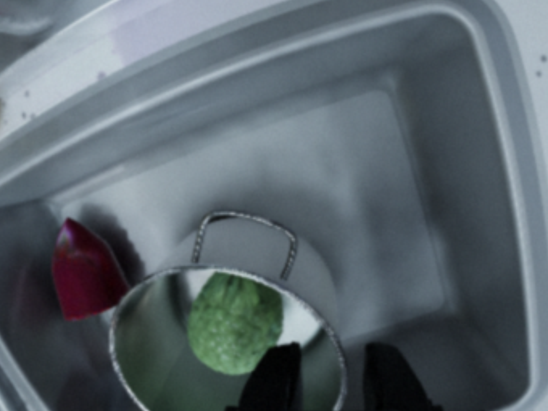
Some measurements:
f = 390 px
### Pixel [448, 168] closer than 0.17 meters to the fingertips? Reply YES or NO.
YES.

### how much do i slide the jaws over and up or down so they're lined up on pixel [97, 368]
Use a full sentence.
Getting the TCP in line with pixel [97, 368] takes 0.134 meters to the left and 0.041 meters down.

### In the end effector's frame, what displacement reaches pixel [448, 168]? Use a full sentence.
Measured from the fingertips in the gripper's frame, pixel [448, 168] lies 0.048 meters to the right, 0.073 meters up and 0.031 meters forward.

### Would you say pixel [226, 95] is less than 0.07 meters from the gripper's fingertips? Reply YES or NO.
NO.

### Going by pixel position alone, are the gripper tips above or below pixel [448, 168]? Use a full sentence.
In the image, the gripper tips are below pixel [448, 168].

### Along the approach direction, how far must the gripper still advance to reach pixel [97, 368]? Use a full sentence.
In the pointing direction, the distance still to close between the jaws and pixel [97, 368] is 0.029 meters.

